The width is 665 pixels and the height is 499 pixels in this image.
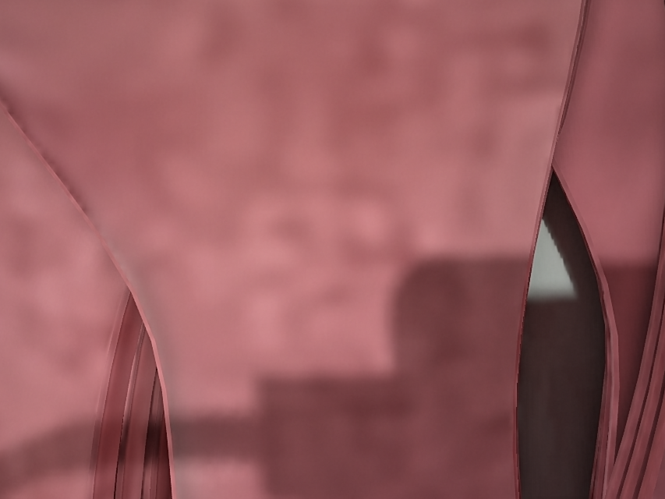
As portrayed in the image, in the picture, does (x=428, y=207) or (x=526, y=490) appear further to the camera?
(x=526, y=490)

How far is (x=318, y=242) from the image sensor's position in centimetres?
12.7

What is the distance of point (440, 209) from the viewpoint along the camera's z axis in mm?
127

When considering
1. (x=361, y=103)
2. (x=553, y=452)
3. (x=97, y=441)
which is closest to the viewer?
(x=361, y=103)

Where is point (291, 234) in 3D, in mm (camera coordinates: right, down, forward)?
(-6, -2, 127)

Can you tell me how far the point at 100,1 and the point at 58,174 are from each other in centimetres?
2.3

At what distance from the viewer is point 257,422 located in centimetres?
13.3

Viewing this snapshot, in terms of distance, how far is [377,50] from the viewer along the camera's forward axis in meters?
0.12

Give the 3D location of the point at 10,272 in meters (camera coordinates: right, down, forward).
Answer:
(-0.054, 0.004, 0.153)

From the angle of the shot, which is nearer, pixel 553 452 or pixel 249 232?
pixel 249 232

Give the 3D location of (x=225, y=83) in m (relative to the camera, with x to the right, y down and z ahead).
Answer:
(-0.014, -0.021, 0.120)

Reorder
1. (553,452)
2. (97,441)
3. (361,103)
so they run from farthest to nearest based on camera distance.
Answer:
1. (553,452)
2. (97,441)
3. (361,103)

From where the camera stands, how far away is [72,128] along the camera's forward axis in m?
0.12

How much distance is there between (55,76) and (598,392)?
107mm

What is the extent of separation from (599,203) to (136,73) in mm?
69

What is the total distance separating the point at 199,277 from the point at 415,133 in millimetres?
35

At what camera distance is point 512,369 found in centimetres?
13.4

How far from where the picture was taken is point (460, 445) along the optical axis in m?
0.14

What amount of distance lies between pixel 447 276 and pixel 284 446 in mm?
34

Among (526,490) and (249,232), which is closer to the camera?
(249,232)

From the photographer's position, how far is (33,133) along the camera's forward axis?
0.12 m

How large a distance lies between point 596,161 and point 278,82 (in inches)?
1.95

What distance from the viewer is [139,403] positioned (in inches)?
5.94
